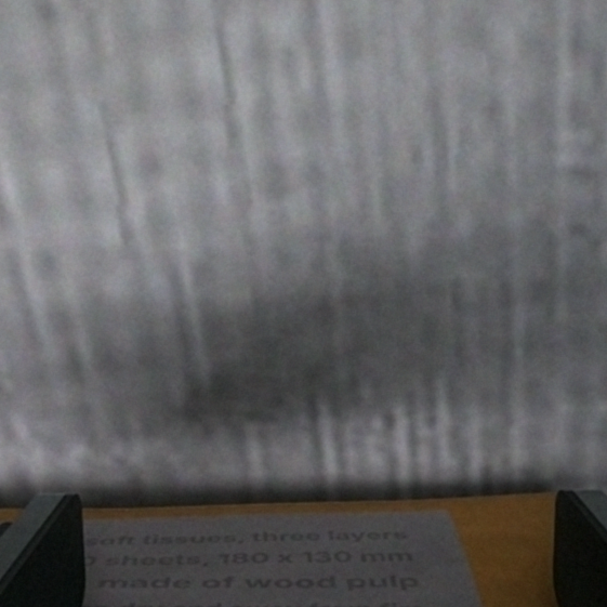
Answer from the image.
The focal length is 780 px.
Say how far the point at <208, 416> is from the point at <45, 325>. (in centimeters)
4

Say how far the point at <131, 71> is from the point at <585, 100>. (in centimeters)
9

Say how far the point at <355, 305> is from the point at <273, 99>. (in centimeters)
5

